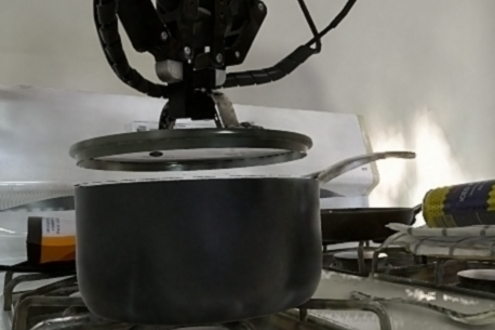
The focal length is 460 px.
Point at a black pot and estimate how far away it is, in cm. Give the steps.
Pixel: (261, 233)
Edges: (243, 177), (258, 316)
Span in pixels = √((258 - 243)² + (316 - 177)²) = 140 px
Physical span ≈ 7.9 cm
Depth = focal length · physical span / span in pixels = 460 · 7.9 / 140 = 26.0 cm
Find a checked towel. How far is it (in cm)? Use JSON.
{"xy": [429, 243], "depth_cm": 49.0}
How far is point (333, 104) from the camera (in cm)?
122.3
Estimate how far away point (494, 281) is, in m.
0.505
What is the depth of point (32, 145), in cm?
61.6
